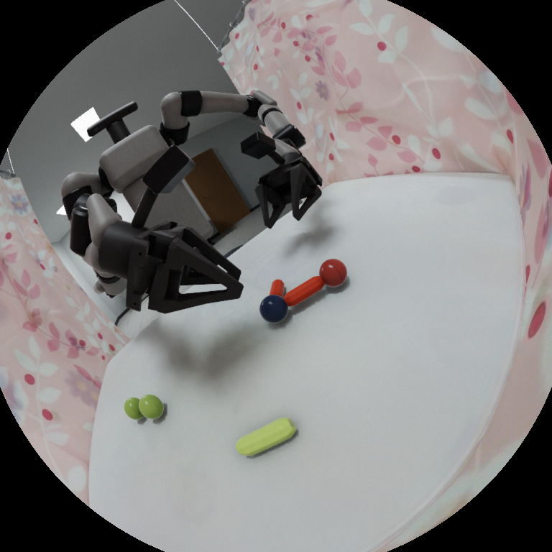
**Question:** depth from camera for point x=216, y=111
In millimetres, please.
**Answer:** Roughly 462 mm.

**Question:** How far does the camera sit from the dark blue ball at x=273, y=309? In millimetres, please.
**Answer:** 228 mm from the camera.

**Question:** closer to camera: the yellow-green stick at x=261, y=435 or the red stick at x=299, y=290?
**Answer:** The yellow-green stick, it seems.

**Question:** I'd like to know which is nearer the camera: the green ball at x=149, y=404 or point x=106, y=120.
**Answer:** The green ball at x=149, y=404 is nearer the lens.

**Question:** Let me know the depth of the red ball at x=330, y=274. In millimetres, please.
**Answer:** Depth: 227 mm.

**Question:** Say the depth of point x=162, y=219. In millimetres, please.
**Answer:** Maybe 503 mm.

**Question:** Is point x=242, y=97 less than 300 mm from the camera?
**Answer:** Nope.

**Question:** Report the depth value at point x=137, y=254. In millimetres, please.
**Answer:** It's about 129 mm away.

